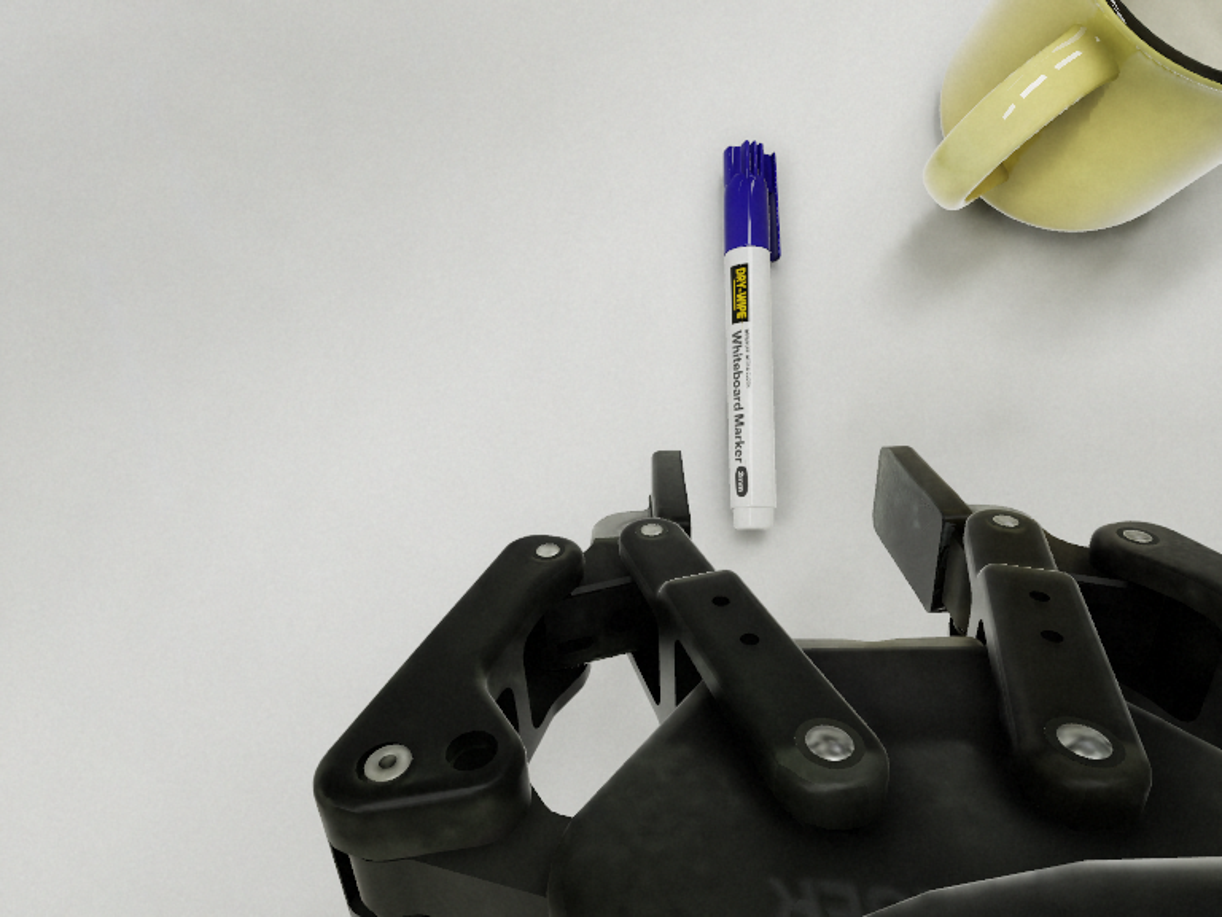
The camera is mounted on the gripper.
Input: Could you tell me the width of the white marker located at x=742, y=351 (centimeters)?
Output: Approximately 1.5 cm.
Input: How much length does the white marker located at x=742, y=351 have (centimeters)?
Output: About 9.3 cm.
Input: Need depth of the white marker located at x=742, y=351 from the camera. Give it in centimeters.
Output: The white marker located at x=742, y=351 sits about 23.1 cm away.
